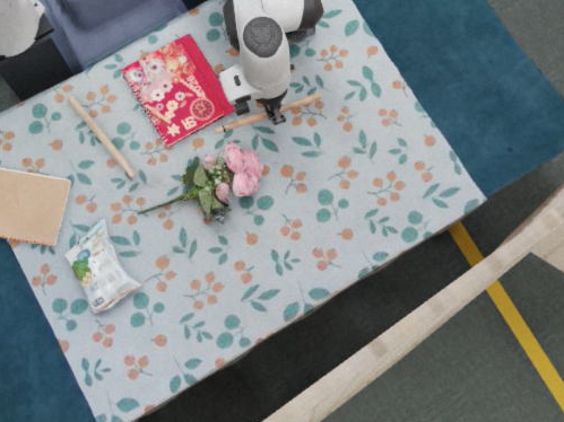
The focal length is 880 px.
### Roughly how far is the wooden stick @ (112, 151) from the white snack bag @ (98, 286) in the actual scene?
0.29 metres

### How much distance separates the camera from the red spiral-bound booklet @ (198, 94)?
1.91 metres

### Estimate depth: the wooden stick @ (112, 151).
1.87 metres

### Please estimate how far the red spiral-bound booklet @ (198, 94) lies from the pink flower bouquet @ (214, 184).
0.21 metres

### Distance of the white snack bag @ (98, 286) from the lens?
1.78 metres

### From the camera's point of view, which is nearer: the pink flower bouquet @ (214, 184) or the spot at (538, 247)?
the pink flower bouquet @ (214, 184)

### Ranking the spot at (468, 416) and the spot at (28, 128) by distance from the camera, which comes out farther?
the spot at (468, 416)

